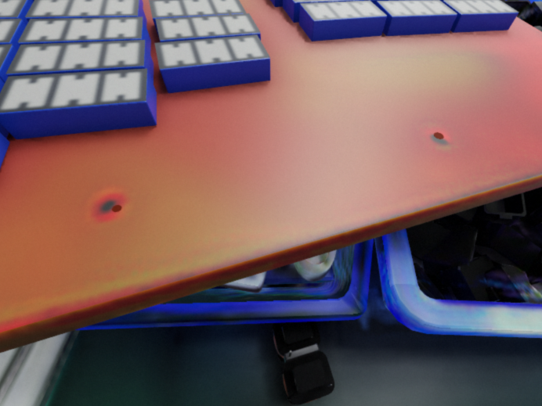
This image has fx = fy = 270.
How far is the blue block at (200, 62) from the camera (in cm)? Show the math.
True size ≈ 4.2 cm
Edges: (159, 68), (268, 54)
Size in pixels = √((268 - 159)² + (68 - 54)²) = 110 px
Depth = focal length × true size / size in pixels = 270 × 4.2 / 110 = 10.3 cm
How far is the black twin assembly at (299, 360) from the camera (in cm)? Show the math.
True size ≈ 2.8 cm
Edges: (283, 364), (325, 355)
Size in pixels = √((325 - 283)² + (364 - 355)²) = 43 px
Depth = focal length × true size / size in pixels = 270 × 2.8 / 43 = 17.6 cm
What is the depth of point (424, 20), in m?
0.151
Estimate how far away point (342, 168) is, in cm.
9.4
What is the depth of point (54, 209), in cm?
7.6
